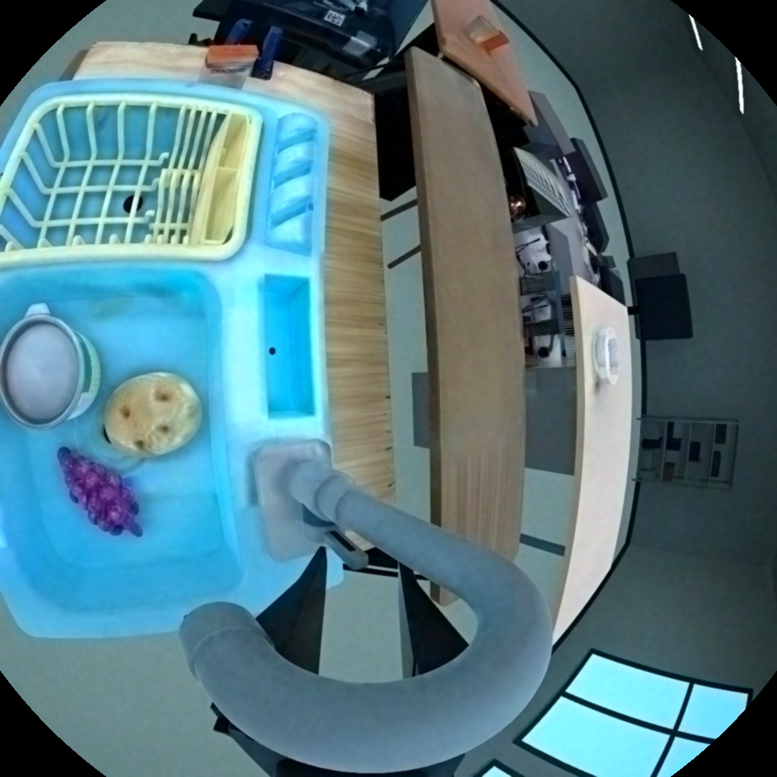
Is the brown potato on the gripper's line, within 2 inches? no
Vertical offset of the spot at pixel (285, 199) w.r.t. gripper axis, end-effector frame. 7.8 inches up
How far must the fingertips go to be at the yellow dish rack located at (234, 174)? 9.5 inches
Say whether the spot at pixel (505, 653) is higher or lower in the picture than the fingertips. lower
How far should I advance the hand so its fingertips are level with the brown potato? 0.9 inches
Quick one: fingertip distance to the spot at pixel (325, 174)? 10.1 inches
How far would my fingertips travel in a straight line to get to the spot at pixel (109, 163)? 12.8 inches
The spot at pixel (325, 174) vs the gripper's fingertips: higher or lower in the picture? higher
